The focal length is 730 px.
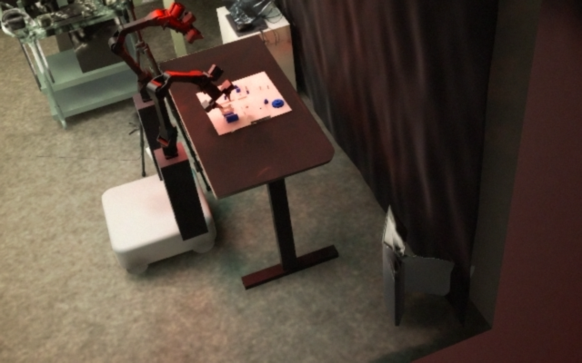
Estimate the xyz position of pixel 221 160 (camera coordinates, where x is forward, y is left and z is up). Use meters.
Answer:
(3.416, 0.326, 0.100)

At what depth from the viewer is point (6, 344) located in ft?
12.194

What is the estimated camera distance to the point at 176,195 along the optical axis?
11.710 feet

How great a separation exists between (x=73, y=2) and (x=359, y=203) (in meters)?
2.253

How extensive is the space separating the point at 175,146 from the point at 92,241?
1.070 metres

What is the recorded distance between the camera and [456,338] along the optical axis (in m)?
3.466

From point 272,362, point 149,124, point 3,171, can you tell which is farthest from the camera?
point 3,171

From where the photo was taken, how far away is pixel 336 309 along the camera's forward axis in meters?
3.659

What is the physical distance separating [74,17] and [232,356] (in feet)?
7.830

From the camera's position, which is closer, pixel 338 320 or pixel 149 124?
pixel 338 320

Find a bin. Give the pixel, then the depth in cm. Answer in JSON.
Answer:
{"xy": [396, 278], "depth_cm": 329.1}

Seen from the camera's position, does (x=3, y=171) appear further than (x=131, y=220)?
Yes

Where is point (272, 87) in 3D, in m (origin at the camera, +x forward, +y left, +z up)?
(3.774, 0.097, 0.488)

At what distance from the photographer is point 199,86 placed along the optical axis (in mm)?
3421

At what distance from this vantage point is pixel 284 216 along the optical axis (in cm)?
356.6

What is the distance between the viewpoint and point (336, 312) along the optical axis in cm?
364.7

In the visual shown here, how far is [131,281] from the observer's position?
393.0 centimetres

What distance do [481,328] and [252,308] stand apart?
44.73 inches
